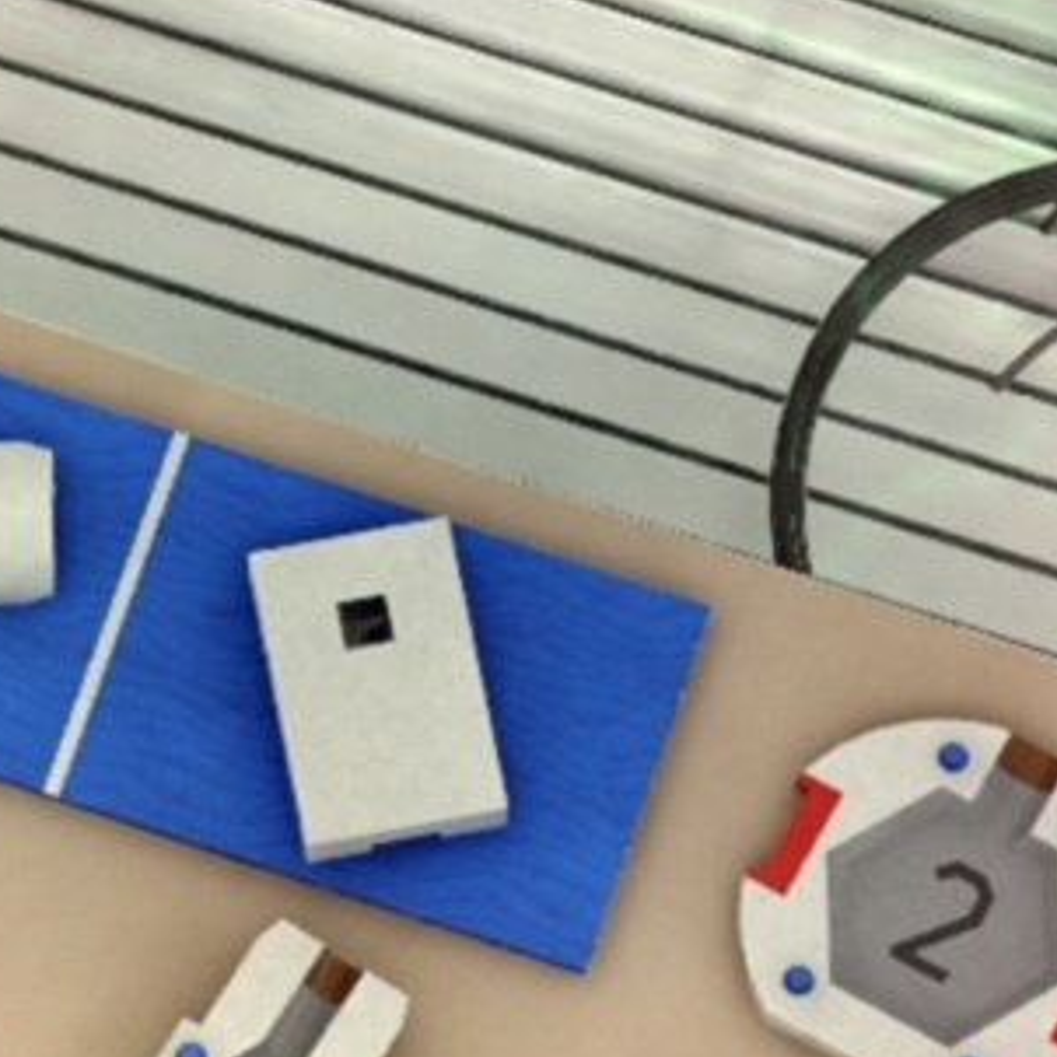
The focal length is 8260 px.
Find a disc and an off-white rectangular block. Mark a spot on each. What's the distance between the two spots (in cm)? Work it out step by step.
Disc: pixel (953, 894), depth: about 266.9 cm
Off-white rectangular block: pixel (390, 708), depth: about 267.0 cm
Offset across the image: about 19.2 cm
Depth offset = 267.0 - 266.9 = 0.1 cm
Straight-line distance = sqrt(offset across the image^2 + depth offset^2) = sqrt(19.2^2 + 0.1^2) = 19.2 cm
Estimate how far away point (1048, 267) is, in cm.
289.1
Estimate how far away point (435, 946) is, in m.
2.677
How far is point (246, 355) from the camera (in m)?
2.888
